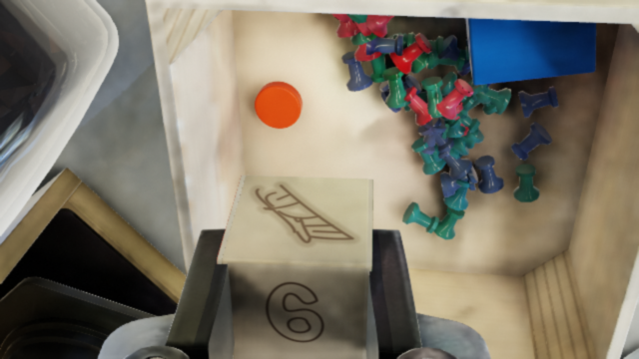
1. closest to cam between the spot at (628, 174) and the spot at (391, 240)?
Going with the spot at (391, 240).
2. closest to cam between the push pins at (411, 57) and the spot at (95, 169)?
Going with the push pins at (411, 57).
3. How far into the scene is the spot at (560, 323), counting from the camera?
Maybe 23.3 centimetres.
